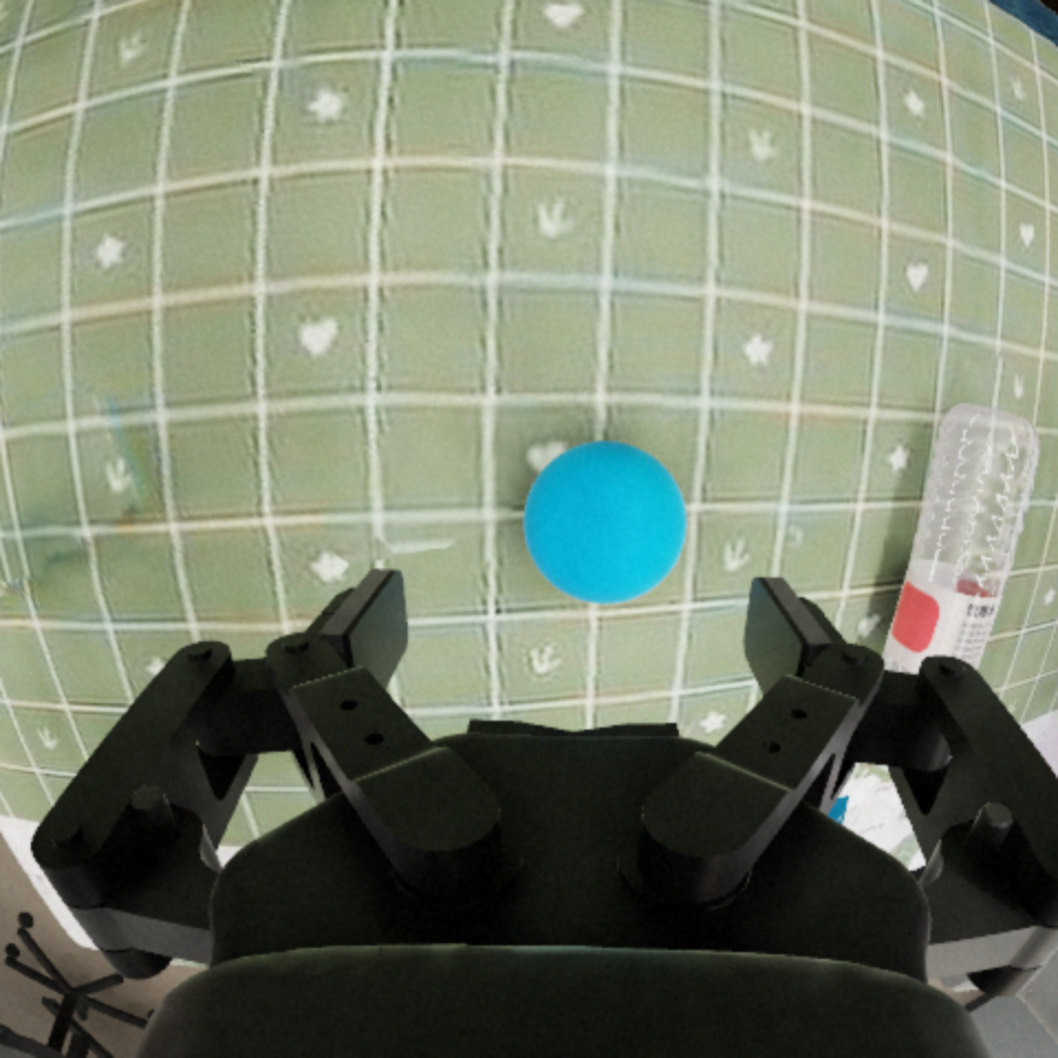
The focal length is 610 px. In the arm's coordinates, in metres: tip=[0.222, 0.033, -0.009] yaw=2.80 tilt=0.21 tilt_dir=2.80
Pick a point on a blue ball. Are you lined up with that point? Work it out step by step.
Blue ball: at (613, 503)
Spot straight below the gripper: (537, 517)
Offset right in the image ~ 0.024 m
Offset up in the image ~ 0.008 m
Image right, in the arm's axes = (cos(yaw), sin(yaw)) = (cos(2.80), sin(2.80)) = (-0.942, 0.335)
Image up, in the arm's axes = (-sin(yaw), cos(yaw)) = (-0.335, -0.942)
Move = offset right * image right + offset up * image up = 0.024 * (-0.942, 0.335) + 0.008 * (-0.335, -0.942) = (-0.025, 0.001) m
New position = tip + move = (0.222, 0.033) + (-0.025, 0.001) = (0.197, 0.034) m
Distance to move = sqrt((-0.025)**2 + 0.001**2) = 0.025 m
Lined up (within 0.02 m)? 0.025 >= 0.02, so no
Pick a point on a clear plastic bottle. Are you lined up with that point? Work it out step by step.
Clear plastic bottle: at (937, 596)
Spot straight below the gripper: (537, 517)
Offset right in the image ~ 0.206 m
Offset up in the image ~ -0.050 m
Image right, in the arm's axes = (cos(yaw), sin(yaw)) = (cos(2.80), sin(2.80)) = (-0.942, 0.335)
Image up, in the arm's axes = (-sin(yaw), cos(yaw)) = (-0.335, -0.942)
Move = offset right * image right + offset up * image up = 0.206 * (-0.942, 0.335) + (-0.050) * (-0.335, -0.942) = (-0.177, 0.116) m
New position = tip + move = (0.222, 0.033) + (-0.177, 0.116) = (0.045, 0.149) m
Distance to move = sqrt((-0.177)**2 + 0.116**2) = 0.212 m
Lined up (within 0.02 m)? 0.212 >= 0.02, so no
